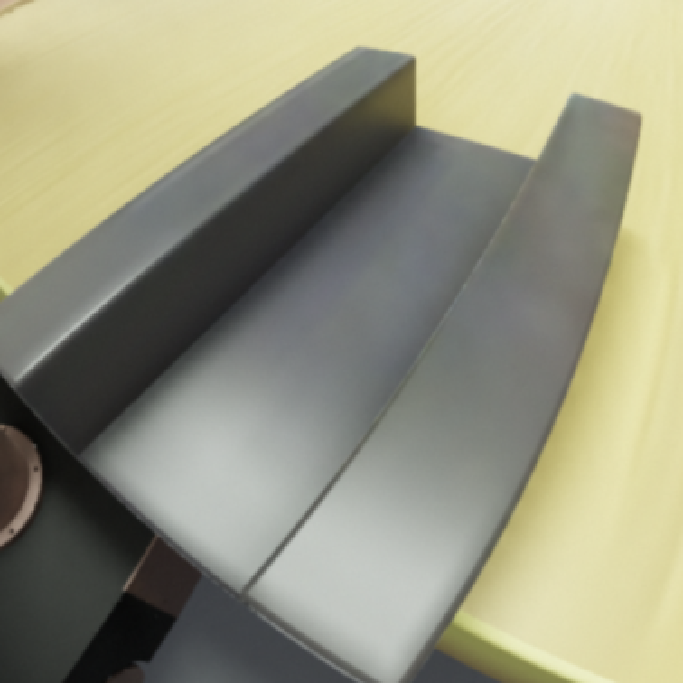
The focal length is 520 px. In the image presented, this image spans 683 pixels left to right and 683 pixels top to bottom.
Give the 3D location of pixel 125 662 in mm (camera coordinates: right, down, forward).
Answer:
(-246, 411, 529)

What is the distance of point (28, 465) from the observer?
0.559 meters

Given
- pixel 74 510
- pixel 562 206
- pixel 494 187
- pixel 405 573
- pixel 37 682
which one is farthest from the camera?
pixel 74 510

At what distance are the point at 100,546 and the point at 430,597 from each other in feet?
1.950

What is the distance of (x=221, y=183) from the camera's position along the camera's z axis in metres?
0.063

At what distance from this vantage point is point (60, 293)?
0.052 metres

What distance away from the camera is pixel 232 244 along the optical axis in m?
0.064

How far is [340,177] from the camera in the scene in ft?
0.265

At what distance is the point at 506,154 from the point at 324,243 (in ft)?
0.135

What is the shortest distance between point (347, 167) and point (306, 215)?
12 millimetres

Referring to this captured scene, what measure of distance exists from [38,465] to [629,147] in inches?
26.52

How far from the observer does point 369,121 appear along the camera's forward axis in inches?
3.20

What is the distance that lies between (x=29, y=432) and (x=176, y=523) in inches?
27.05

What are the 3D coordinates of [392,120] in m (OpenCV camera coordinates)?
(0.010, -0.040, 0.088)

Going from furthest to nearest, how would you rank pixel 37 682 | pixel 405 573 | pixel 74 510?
1. pixel 74 510
2. pixel 37 682
3. pixel 405 573

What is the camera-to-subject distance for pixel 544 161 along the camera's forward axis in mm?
62

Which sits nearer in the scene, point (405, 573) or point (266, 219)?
point (405, 573)

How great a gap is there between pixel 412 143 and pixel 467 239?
0.029 metres

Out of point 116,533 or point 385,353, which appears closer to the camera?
point 385,353

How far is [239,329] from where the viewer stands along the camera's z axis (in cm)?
6.8

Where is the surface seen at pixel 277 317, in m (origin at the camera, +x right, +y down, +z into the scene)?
(-0.008, -0.003, 0.069)

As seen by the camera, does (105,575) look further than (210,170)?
Yes

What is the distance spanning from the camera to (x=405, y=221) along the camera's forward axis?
0.079m
